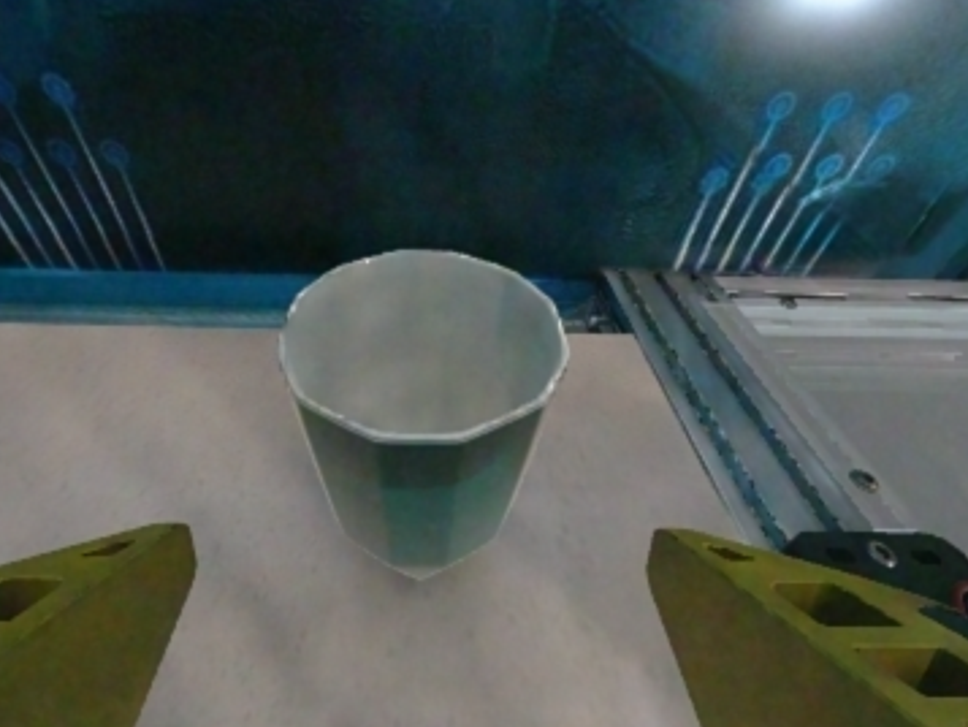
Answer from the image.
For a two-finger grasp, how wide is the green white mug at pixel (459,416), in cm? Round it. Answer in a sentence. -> Width-wise, the green white mug at pixel (459,416) comes in at 8 centimetres.
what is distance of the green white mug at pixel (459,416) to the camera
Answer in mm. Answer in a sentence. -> The green white mug at pixel (459,416) has a depth from the camera of 205 millimetres.
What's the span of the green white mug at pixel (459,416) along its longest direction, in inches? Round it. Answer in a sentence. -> End to end, the green white mug at pixel (459,416) spans about 4 inches.
